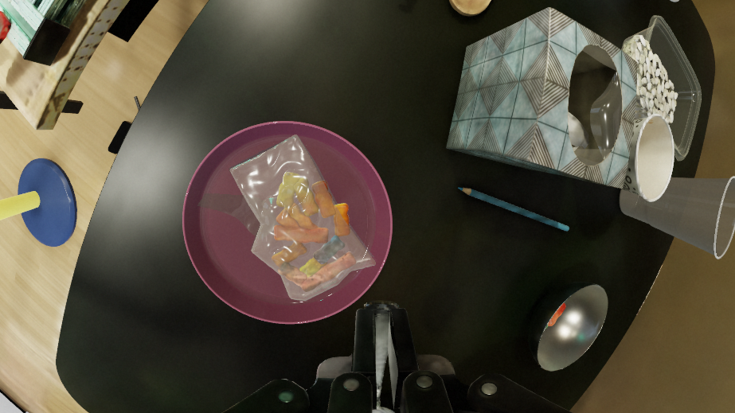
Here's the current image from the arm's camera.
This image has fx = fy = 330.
- Is the gripper's aim off the clear plastic packet seen at (323, 237) by no more than 3 cm?
- No
- Would you say the patterned tissue box seen at (513, 99) is left or right of the gripper?
- The patterned tissue box seen at (513, 99)? right.
- How far is it from the fingertips to the round bowl seen at (544, 344)? [centimetres]
- Approximately 37 cm.
- With 7.2 cm more along my pointing direction, would I still be short of the clear plastic packet seen at (323, 237)?
- Yes
- How much left-right adjustment before the fingers are lined up with the translucent plastic cup seen at (688, 203)? [centimetres]
- Estimate: 37 cm right.
